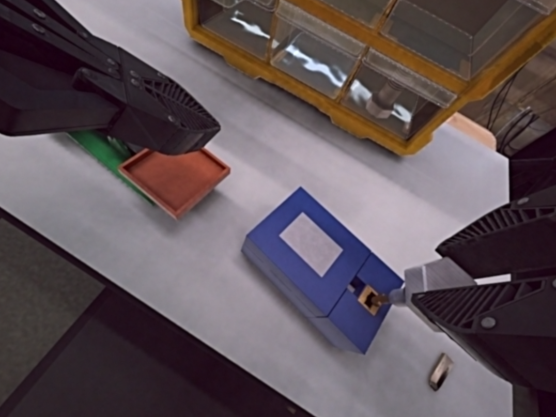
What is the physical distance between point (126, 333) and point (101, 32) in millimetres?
548

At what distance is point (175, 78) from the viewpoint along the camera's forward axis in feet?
1.048

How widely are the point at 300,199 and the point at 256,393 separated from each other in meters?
0.493

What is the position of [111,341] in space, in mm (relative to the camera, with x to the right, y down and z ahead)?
(-348, 276, 466)

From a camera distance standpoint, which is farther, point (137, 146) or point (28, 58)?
point (137, 146)

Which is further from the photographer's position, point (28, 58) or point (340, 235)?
point (340, 235)

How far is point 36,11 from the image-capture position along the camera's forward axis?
3.58 inches

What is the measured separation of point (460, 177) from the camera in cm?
37.6

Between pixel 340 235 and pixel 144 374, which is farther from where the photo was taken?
pixel 144 374

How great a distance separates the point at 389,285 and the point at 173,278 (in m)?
0.198

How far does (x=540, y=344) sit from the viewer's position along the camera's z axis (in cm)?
7.0

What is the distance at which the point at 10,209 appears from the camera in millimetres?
203

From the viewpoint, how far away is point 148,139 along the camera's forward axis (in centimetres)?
13.3

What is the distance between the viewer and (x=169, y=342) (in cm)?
49.0

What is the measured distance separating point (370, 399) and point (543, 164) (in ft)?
4.366

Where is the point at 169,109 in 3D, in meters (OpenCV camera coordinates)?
(-0.066, -0.060, 0.135)

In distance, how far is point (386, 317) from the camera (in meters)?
0.246

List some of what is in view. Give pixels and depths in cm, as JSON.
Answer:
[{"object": "blue box", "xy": [315, 287], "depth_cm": 18.8}, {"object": "small rectangular block", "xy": [439, 370], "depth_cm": 23.2}]
